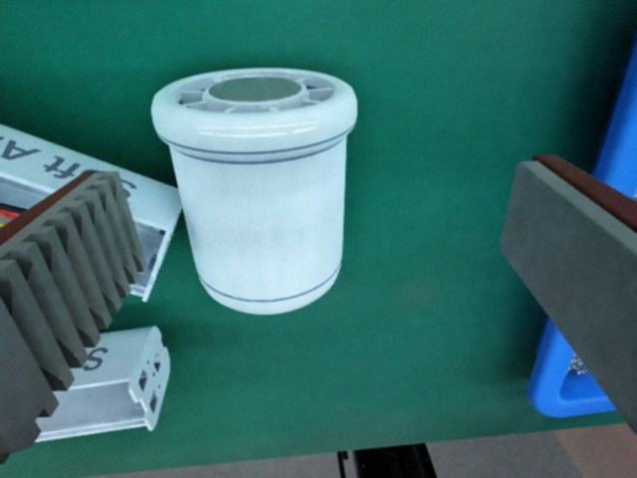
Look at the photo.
Please compare the surface at (117, 84) and the surface at (236, 86) and say which is nearer to the camera.
A) the surface at (236, 86)
B) the surface at (117, 84)
A
What's the distance from my viewpoint to the surface at (617, 43)?
A) 0.250 m
B) 0.144 m
B
I'd like to know the distance between the surface at (117, 84) and the white cylinder located at (271, 183).
A) 0.074 m
B) 0.129 m
C) 0.024 m
D) 0.043 m
A
How far is it from the surface at (163, 92) over to the surface at (617, 43)?
A) 0.154 m
B) 0.063 m
C) 0.098 m
D) 0.040 m
A
distance camera the white cylinder located at (271, 183)
A) 0.101 m
B) 0.154 m
A
